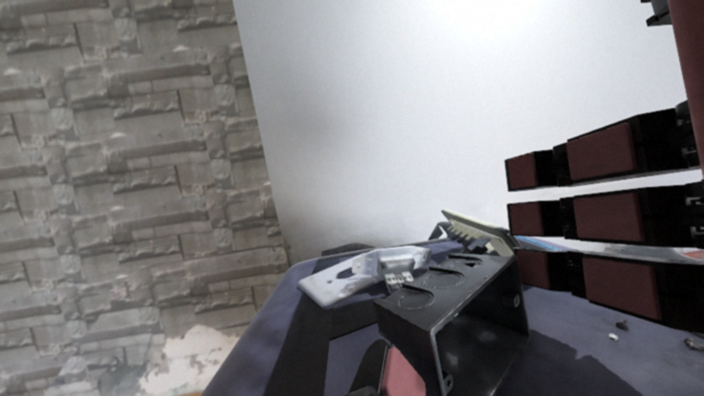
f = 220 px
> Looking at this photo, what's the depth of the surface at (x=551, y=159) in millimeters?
153
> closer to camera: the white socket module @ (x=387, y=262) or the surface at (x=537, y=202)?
surface at (x=537, y=202)
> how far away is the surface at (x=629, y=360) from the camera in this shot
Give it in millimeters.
128
